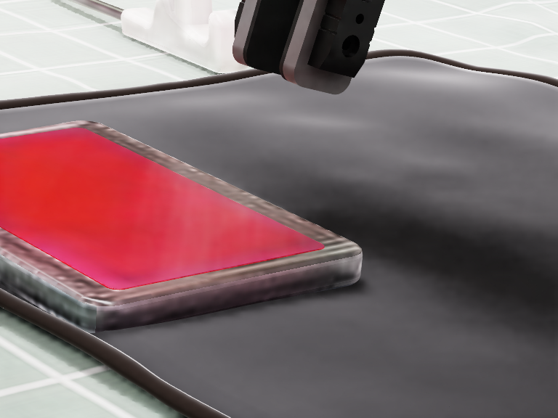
Estimate the real-world distance between point <102, 129> and the red ink pad case at pixel <97, 259>.
11.4 cm
Find the real distance, not the image one, between point <45, 134> and point <73, 155>.
2.1 cm
Point <102, 129> closer than the red ink pad case at pixel <97, 259>? Answer yes or no.
No
What is the distance between the camera and point <73, 155>?
58.4 cm
How far are point <263, 93> and point <294, 54> from each other?
14.1 cm
is point <263, 93> closer than 50 cm to the camera
Answer yes or no.
No
Tell me how far into the scene point <294, 54> sits, measured from the camera.
56.3 cm
Camera distance of point <45, 134>?
60.1 cm
